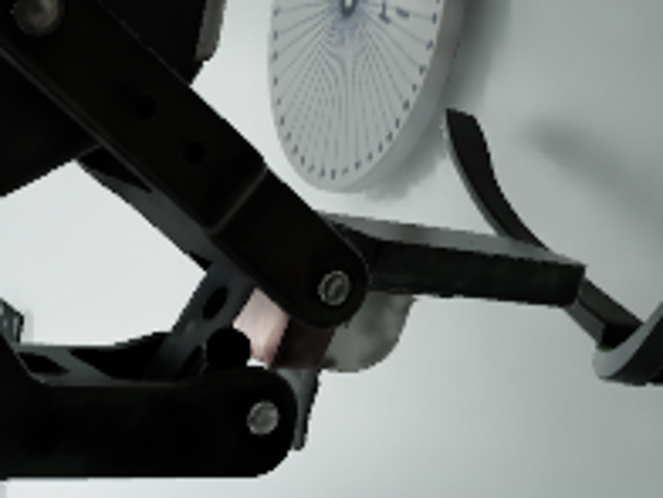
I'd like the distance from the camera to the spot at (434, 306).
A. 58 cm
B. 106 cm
A.
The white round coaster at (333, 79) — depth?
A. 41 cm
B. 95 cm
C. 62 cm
C.
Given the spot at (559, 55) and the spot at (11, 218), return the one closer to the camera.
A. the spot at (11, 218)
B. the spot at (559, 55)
B.
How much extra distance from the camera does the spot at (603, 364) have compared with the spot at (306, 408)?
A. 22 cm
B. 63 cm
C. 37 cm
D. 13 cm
D.
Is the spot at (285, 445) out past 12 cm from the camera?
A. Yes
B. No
A.
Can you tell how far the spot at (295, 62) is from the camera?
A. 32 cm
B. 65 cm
B.
